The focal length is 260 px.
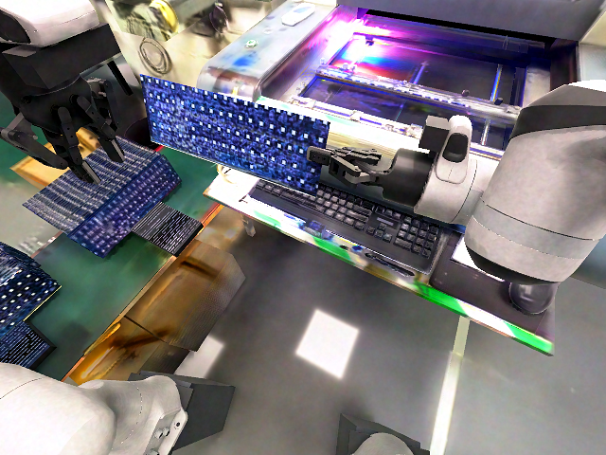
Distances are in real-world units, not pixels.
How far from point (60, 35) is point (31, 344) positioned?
0.833 meters

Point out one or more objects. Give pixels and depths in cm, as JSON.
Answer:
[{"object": "blue board", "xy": [176, 117], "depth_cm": 49.1}, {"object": "black slotted rack", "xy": [169, 226], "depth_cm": 87.8}, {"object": "metal rail", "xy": [500, 112], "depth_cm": 57.5}, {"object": "black mouse mat", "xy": [468, 280], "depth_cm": 52.0}]

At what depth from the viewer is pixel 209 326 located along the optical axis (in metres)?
1.125

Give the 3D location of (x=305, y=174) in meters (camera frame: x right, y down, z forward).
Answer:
(0.004, -0.086, 0.434)

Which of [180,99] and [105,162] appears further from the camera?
[105,162]

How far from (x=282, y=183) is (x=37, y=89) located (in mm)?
308

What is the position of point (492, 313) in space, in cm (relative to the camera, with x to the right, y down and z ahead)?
(34.9, 15.8, 48.5)

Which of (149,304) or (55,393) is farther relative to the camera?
(149,304)

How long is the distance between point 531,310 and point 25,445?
0.739 meters

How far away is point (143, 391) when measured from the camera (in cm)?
53.8

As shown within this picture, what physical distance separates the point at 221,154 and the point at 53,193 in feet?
2.297

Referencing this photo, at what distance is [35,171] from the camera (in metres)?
1.146

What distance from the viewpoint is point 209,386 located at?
0.776 meters

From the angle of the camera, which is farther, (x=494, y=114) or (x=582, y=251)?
(x=494, y=114)

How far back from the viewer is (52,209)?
78.8cm

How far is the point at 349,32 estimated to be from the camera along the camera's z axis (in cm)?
83.3

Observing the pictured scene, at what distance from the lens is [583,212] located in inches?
8.07

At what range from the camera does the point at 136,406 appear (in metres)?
0.498
